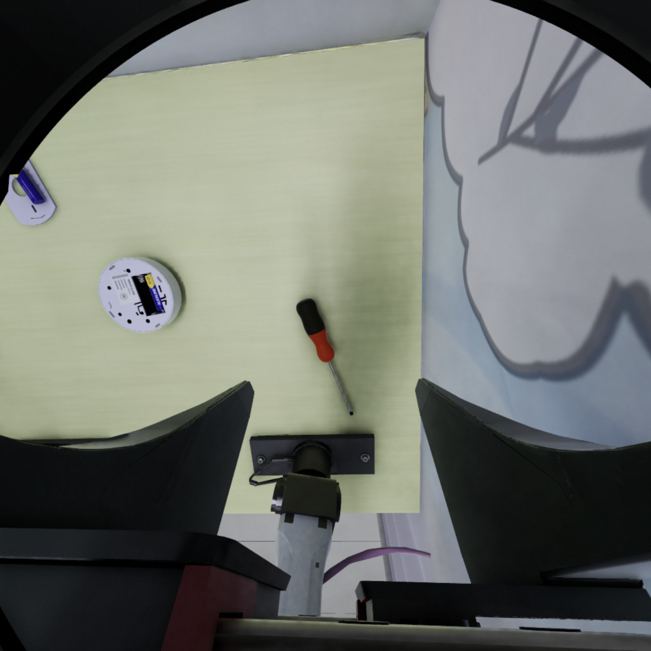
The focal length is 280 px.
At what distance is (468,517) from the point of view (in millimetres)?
97

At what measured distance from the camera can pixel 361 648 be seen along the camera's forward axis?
0.028 metres

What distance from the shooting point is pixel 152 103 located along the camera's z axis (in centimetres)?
35.1

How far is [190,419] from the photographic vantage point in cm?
9.5

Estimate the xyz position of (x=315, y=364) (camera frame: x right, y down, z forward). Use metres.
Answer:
(-0.015, 0.061, 0.446)

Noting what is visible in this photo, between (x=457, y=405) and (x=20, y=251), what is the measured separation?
594 millimetres

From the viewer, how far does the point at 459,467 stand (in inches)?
3.97

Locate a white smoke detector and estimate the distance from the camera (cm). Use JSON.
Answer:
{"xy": [120, 282], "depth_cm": 38.2}

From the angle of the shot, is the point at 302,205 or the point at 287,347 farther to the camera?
the point at 287,347

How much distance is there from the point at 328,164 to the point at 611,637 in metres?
0.411

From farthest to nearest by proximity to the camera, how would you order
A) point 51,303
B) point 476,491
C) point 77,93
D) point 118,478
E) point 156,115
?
point 51,303 > point 156,115 > point 476,491 > point 118,478 > point 77,93

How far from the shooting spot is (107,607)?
27mm

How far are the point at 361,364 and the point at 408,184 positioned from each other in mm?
260

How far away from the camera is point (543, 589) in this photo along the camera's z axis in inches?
2.39

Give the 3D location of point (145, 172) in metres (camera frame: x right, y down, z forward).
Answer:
(-0.237, -0.201, 0.374)

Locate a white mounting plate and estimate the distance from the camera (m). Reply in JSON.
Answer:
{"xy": [20, 211], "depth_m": 0.390}

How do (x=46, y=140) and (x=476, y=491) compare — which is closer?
(x=476, y=491)

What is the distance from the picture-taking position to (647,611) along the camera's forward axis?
0.190 feet

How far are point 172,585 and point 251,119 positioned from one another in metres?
0.436

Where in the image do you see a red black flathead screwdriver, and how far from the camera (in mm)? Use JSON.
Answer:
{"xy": [312, 328], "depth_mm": 396}
